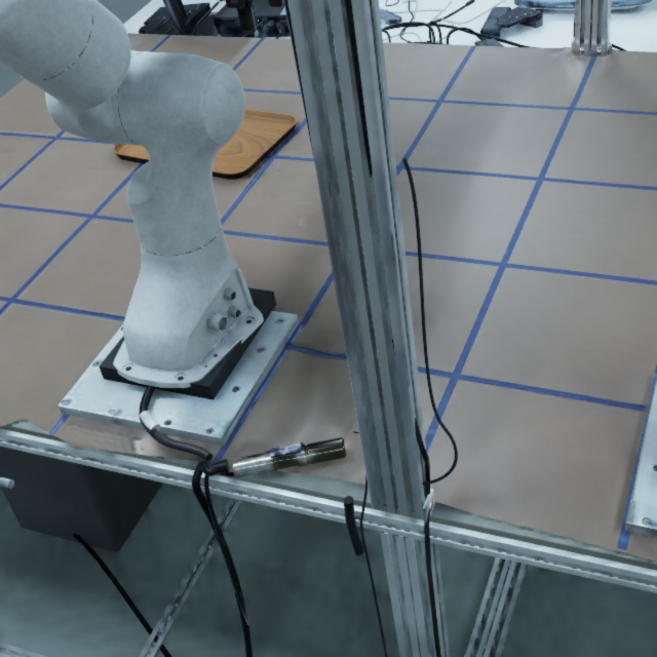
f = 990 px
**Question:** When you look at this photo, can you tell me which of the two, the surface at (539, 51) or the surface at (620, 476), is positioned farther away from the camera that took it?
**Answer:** surface at (539, 51)

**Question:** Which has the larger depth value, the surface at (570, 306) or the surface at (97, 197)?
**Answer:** surface at (97, 197)

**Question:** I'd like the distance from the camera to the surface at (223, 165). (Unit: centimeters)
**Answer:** 179

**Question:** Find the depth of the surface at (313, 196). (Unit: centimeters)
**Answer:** 167

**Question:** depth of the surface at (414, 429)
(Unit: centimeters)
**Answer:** 103

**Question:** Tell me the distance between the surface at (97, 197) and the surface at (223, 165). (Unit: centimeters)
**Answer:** 23

